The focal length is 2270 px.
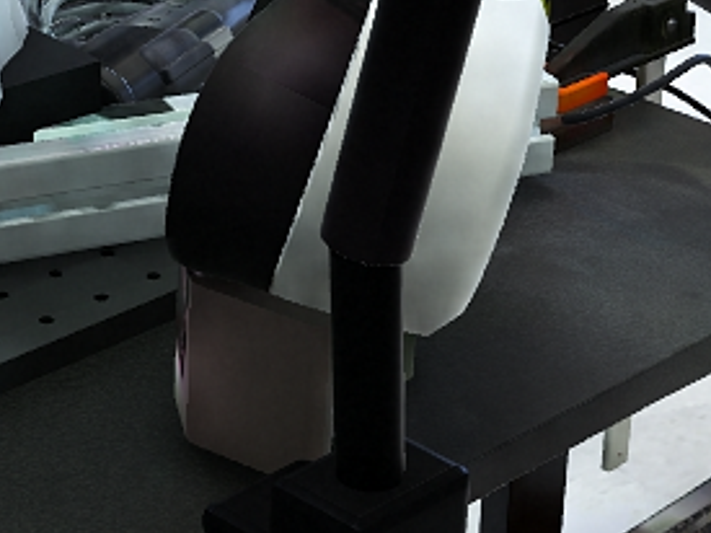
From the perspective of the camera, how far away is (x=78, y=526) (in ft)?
2.287

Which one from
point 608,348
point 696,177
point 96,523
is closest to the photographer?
point 96,523

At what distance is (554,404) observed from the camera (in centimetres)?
77.8

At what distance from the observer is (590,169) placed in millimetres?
956

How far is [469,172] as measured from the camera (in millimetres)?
663

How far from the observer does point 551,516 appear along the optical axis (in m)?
1.739

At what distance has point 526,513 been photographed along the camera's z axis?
170.9 centimetres

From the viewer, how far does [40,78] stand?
0.824m

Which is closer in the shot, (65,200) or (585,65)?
(65,200)

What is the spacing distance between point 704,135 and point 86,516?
398mm

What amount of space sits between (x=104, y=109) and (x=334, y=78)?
0.214 metres

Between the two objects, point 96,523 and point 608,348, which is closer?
point 96,523

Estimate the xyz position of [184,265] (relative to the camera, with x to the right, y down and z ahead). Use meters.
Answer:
(-0.053, 0.000, 0.709)

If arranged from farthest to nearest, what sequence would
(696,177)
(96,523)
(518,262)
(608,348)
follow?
1. (696,177)
2. (518,262)
3. (608,348)
4. (96,523)

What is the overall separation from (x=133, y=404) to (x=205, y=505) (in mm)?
66

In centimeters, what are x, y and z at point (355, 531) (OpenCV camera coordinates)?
(0.0, 7.4, 63.3)

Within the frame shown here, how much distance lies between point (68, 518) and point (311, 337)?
9.4cm

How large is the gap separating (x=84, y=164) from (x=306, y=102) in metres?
0.183

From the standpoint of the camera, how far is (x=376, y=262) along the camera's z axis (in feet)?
1.974

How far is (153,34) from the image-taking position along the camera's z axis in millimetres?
925

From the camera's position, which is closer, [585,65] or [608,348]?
[608,348]

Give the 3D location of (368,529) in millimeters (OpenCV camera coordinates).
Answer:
(4, 73, 634)

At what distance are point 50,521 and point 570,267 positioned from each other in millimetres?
259
